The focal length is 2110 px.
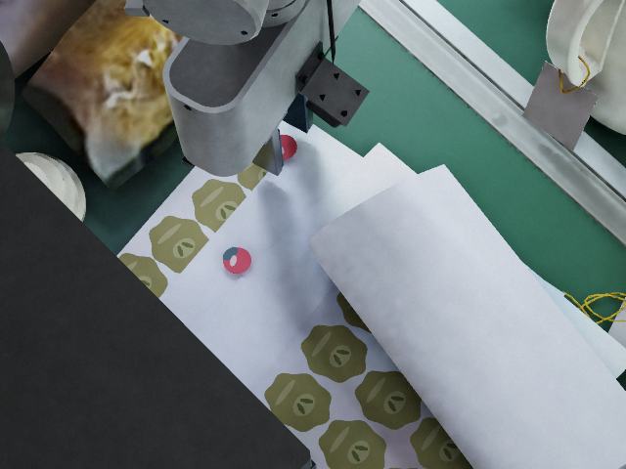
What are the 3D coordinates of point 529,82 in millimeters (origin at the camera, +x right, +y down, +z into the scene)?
(141, -99, 1377)

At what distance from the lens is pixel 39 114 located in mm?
1378

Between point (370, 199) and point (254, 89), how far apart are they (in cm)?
16.5

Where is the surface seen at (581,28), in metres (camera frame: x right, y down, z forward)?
(0.154, -0.118, 1.212)

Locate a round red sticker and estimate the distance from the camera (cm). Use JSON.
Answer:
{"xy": [238, 259], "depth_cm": 132.4}

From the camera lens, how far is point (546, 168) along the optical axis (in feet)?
4.42

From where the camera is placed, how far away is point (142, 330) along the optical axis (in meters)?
0.61

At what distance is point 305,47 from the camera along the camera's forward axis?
1208 mm

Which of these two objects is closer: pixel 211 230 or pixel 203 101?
pixel 203 101

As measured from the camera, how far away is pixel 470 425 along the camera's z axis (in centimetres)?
123.5

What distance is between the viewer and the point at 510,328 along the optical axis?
1263 mm

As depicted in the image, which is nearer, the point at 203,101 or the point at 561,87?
the point at 203,101

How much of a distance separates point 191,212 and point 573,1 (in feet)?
0.95

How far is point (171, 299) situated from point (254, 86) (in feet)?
0.69

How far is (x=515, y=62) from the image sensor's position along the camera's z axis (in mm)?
1383

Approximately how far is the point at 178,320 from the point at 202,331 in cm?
69.3

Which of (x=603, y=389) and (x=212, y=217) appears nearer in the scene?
(x=603, y=389)

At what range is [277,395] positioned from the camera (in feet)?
4.22
